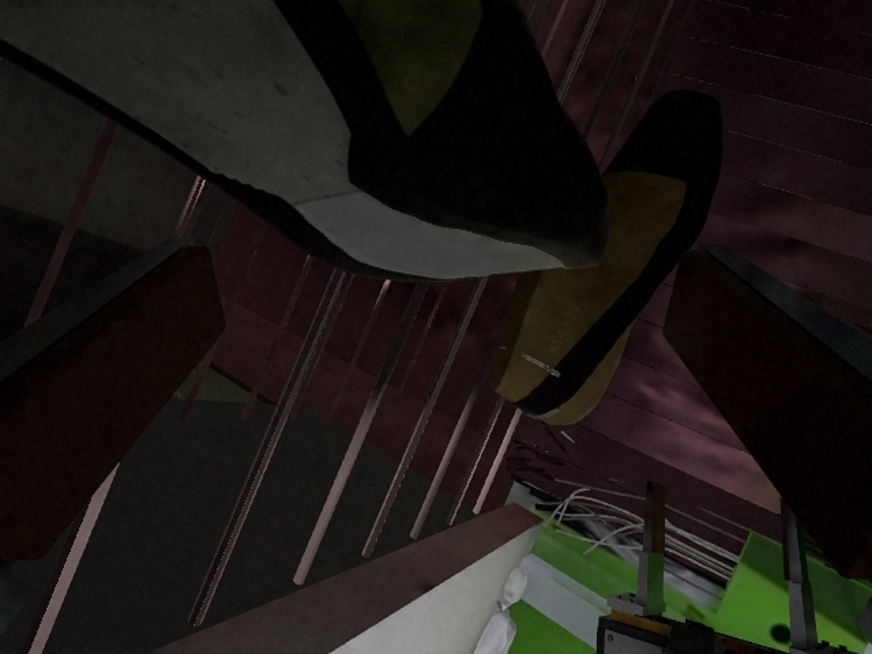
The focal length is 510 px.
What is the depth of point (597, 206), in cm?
14.1
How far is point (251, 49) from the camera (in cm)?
7.9
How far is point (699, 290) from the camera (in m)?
0.074
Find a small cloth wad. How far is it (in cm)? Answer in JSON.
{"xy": [518, 577], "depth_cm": 42.4}
